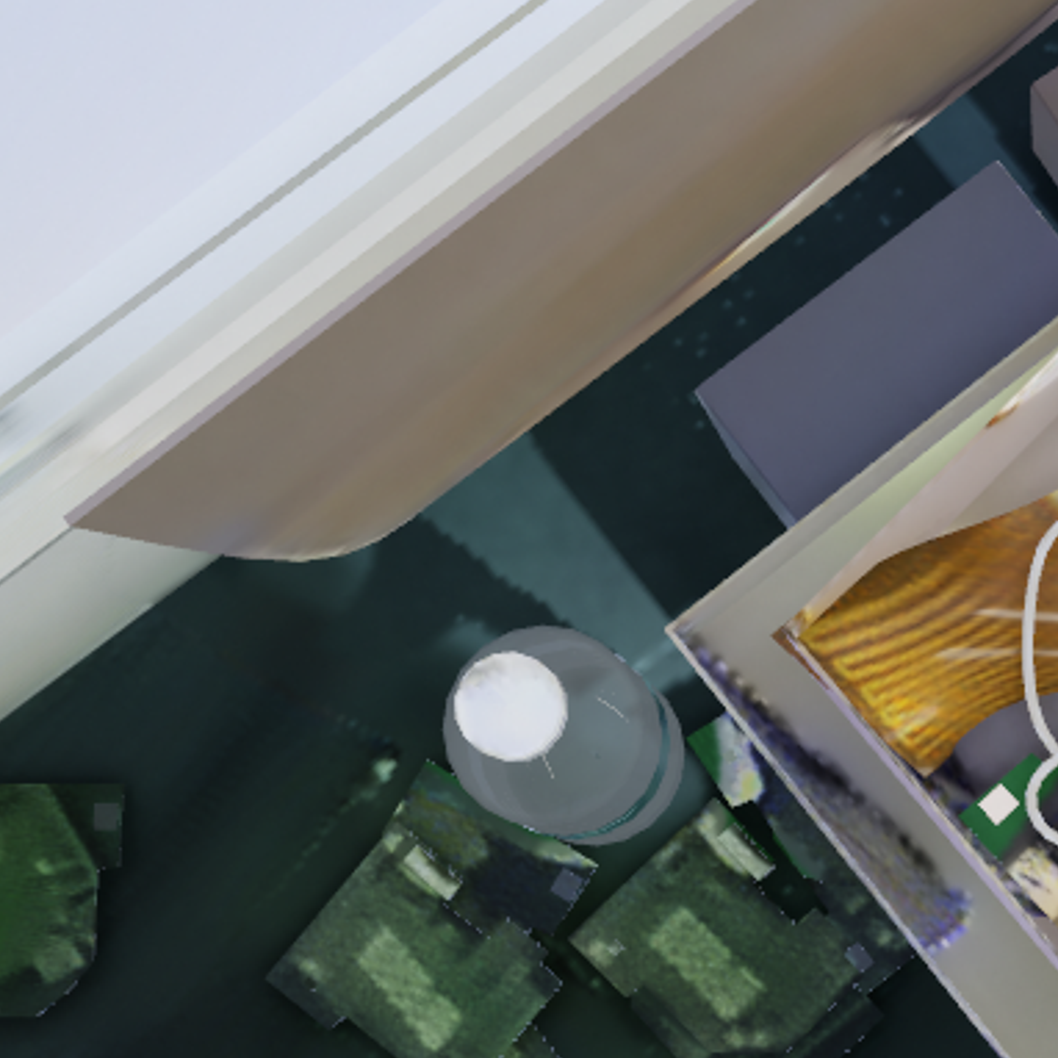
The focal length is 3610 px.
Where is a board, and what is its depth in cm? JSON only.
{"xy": [494, 862], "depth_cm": 124.6}
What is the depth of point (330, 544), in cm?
101.1
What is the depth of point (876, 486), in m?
1.11
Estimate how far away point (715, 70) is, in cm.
91.9
